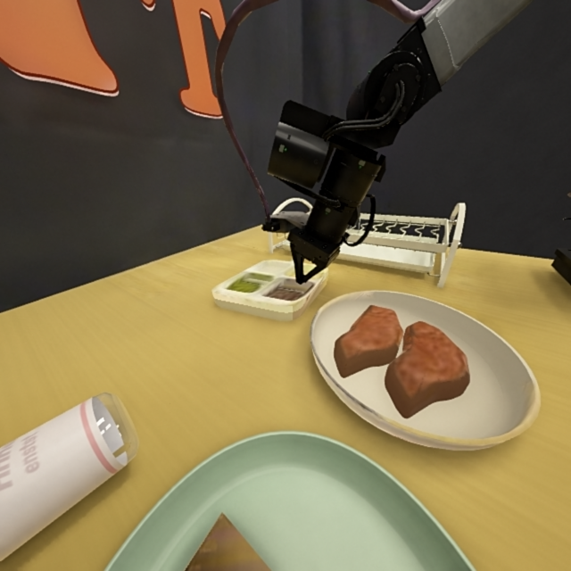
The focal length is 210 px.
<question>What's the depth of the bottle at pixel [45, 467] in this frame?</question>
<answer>roughly 5.0 in</answer>
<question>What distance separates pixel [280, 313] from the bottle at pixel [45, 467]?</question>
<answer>roughly 9.7 in</answer>
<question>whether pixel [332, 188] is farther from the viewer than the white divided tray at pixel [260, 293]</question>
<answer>no</answer>
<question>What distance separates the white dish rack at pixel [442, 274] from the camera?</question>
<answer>roughly 15.0 in</answer>
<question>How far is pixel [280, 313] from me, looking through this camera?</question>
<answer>roughly 12.5 in</answer>
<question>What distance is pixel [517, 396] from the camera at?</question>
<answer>roughly 7.3 in</answer>
